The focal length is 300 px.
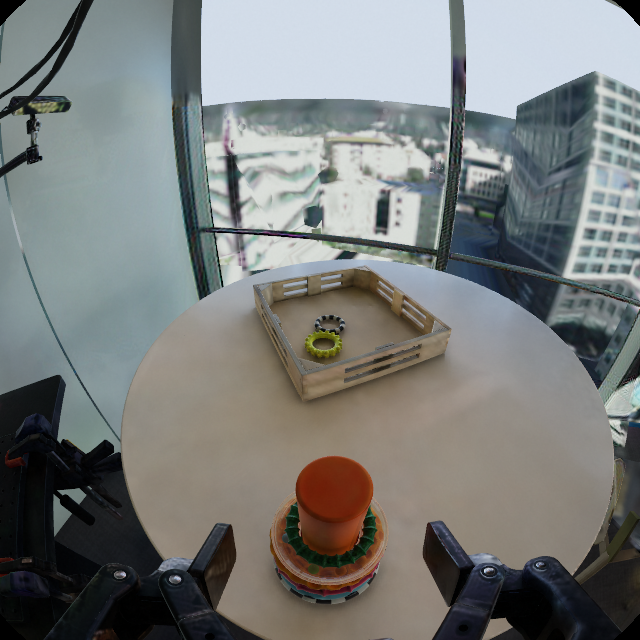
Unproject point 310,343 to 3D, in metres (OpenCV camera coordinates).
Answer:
(-0.017, 0.041, 0.524)

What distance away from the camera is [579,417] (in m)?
0.361

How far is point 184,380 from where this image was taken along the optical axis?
459mm

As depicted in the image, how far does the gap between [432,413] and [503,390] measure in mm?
150

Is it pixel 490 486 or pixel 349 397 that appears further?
pixel 349 397

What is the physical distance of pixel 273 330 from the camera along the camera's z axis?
0.522 metres

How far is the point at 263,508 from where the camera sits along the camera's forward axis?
0.947ft

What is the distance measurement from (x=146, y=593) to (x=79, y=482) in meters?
0.441

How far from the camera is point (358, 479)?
0.449ft

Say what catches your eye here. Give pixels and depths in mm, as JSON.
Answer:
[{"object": "yellow-green ring", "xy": [310, 349], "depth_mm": 512}, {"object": "green ring", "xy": [343, 560], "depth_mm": 144}, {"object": "wooden tray", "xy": [368, 322], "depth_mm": 599}, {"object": "clear ring", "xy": [380, 537], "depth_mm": 163}]

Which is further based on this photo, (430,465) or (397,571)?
(430,465)

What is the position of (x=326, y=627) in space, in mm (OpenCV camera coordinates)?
(6, 288, 174)

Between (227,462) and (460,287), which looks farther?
(460,287)

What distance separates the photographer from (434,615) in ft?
0.572

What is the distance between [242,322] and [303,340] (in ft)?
0.478

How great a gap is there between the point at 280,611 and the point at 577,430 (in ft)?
1.626

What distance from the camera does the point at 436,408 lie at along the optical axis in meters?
0.413

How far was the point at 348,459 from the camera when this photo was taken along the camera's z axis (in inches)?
5.80
